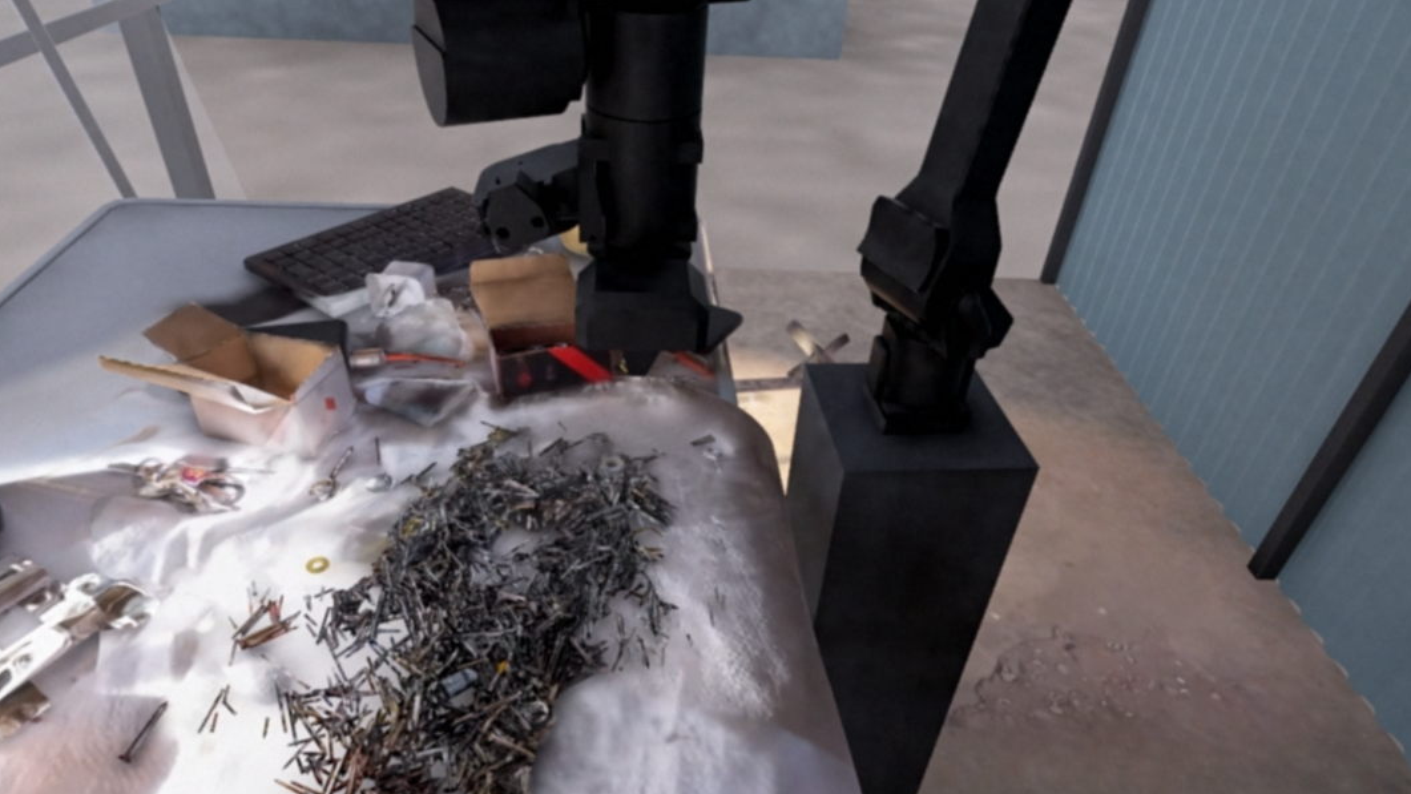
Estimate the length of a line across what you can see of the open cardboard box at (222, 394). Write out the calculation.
True size ≈ 8.0 cm
Opposite edges: (210, 437), (242, 328)
Apparent size = √((242 - 210)² + (437 - 328)²) = 114 px
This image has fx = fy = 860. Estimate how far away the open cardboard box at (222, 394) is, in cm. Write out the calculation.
Depth = focal length · true size / apparent size = 860 · 8.0 / 114 = 60.4 cm
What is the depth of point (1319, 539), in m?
1.612
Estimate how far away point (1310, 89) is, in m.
1.687
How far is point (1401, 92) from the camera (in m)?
1.474
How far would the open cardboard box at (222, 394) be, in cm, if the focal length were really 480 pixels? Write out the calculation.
Depth = focal length · true size / apparent size = 480 · 8.0 / 114 = 33.7 cm
